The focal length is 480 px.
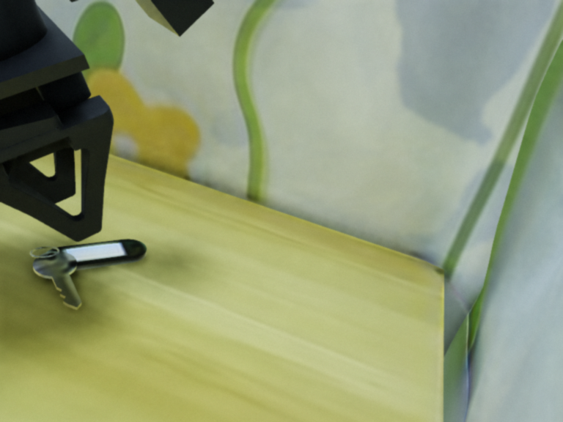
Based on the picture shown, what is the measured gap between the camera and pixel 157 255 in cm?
31.2

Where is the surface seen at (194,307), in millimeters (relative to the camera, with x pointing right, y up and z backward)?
(-50, -55, -274)

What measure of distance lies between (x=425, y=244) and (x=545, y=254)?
0.14 metres

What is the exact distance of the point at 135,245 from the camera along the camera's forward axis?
1.016 ft

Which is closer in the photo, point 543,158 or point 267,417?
point 267,417

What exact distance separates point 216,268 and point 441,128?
0.18 meters

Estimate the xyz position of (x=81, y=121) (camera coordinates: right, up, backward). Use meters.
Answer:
(-0.086, 0.039, -0.207)

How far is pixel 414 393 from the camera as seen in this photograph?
24.7cm

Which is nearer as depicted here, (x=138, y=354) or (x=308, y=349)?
(x=138, y=354)

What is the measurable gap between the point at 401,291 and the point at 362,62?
16.1cm

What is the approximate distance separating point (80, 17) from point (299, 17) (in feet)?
0.63

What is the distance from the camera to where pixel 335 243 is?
371 millimetres

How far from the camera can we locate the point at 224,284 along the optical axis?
29.8 cm

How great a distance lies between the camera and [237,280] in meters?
0.30

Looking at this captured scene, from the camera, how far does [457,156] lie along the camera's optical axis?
0.34 metres

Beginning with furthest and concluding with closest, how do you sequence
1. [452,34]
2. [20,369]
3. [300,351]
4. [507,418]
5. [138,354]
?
1. [452,34]
2. [300,351]
3. [138,354]
4. [20,369]
5. [507,418]

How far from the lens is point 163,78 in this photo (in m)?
0.39

